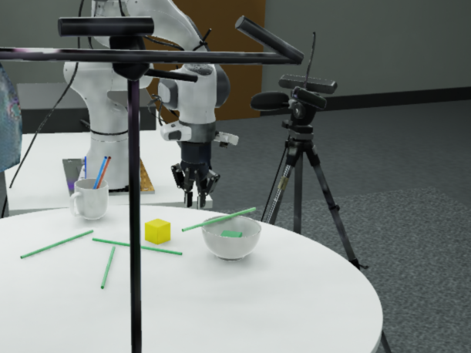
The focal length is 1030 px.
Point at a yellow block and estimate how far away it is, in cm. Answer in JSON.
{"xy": [153, 228], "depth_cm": 269.1}
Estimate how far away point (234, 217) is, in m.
2.690
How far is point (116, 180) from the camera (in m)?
3.031
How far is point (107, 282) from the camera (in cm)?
248.2
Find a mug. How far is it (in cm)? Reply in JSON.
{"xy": [89, 203], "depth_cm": 280.2}
